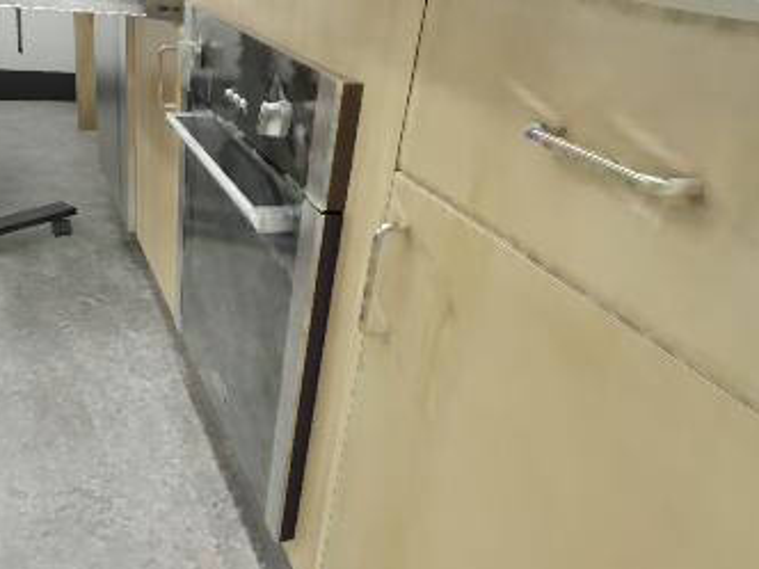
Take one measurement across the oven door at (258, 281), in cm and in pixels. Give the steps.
Actual span ≈ 50.3 cm
Edge pixels: (252, 146), (270, 534)
Apparent span = √((270 - 252)² + (534 - 146)²) = 388 px
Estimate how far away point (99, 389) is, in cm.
141.1
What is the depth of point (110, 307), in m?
1.707
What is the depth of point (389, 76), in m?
0.592
